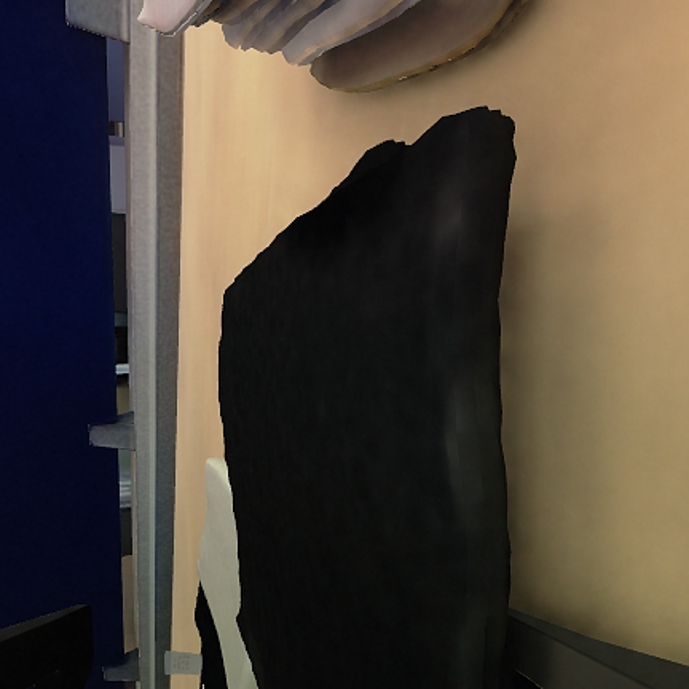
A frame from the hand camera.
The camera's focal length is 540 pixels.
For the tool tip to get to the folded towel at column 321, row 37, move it one centimetre right, sixteen centimetres up and six centimetres forward.
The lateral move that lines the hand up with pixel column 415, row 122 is four centimetres right.
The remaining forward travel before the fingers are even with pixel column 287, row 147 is seventeen centimetres.
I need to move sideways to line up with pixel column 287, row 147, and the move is one centimetre left.
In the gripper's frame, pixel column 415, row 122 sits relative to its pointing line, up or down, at thirteen centimetres up.
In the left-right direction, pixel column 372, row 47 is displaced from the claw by two centimetres right.
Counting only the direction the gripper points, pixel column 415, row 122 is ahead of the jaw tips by five centimetres.
